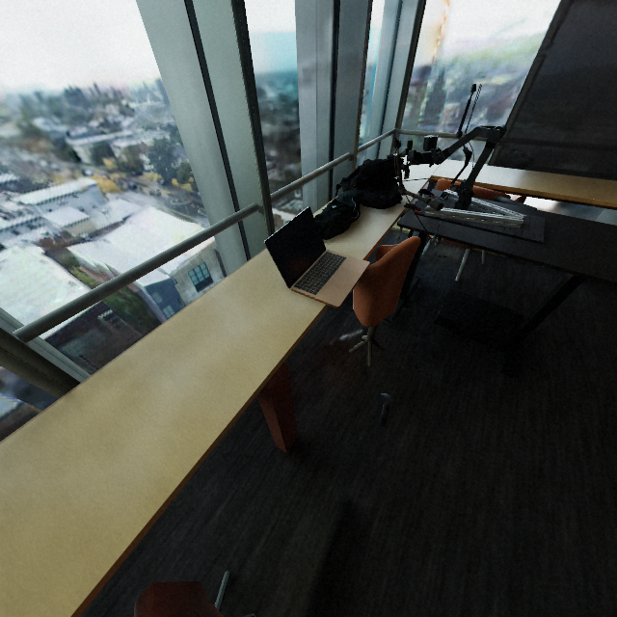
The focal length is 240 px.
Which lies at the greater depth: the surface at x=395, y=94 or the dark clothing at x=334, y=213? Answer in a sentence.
The surface at x=395, y=94 is the more distant one.

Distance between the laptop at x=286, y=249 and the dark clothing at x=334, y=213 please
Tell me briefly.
Approximately 0.42 meters.

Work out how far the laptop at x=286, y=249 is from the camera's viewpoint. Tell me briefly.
Around 0.96 meters.

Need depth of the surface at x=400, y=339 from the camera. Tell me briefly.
Looks like 1.71 meters.

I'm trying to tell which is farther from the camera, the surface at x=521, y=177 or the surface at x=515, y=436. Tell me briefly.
Probably the surface at x=521, y=177.

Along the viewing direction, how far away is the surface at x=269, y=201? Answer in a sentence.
The surface at x=269, y=201 sits about 1.16 meters away.

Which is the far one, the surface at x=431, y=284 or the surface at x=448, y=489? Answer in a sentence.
I'd go with the surface at x=431, y=284.

